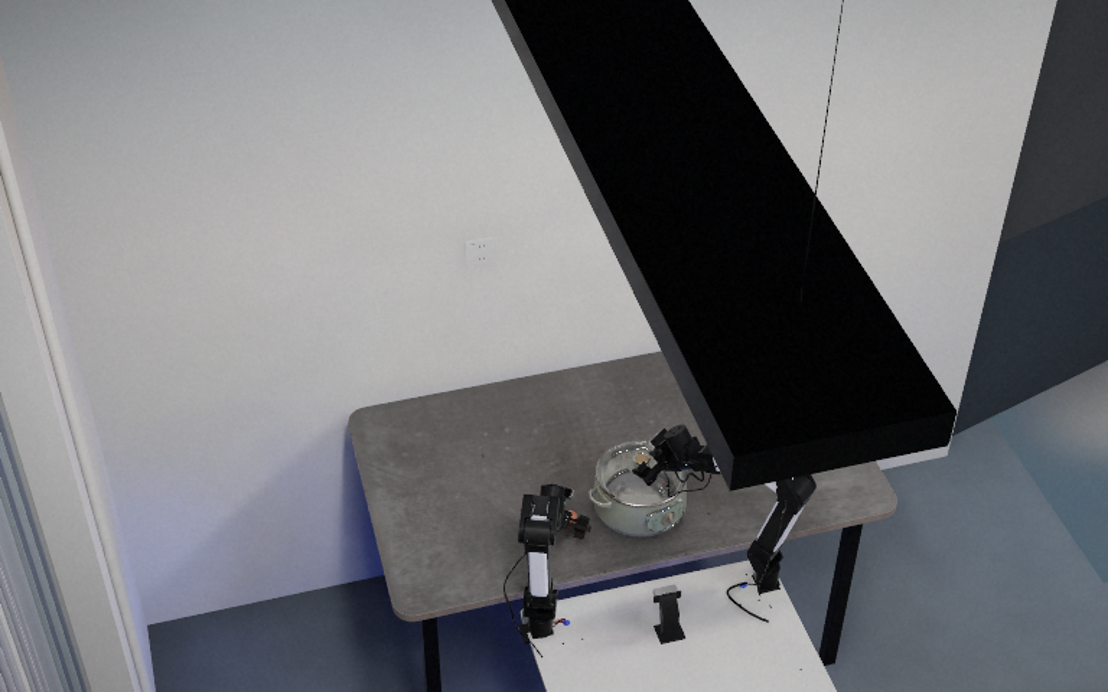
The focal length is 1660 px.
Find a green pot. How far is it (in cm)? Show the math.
Pixel: (673, 511)
Edge pixels: (594, 503), (680, 517)
Span in the image = √((680 − 594)² + (517 − 503)²) = 87 px
Real span ≈ 23.2 cm
Depth = focal length × real span ÷ span in the image = 1660 × 23.2 ÷ 87 = 442.7 cm
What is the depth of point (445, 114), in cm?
414.4
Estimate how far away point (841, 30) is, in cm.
431.5
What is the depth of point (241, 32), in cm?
383.5
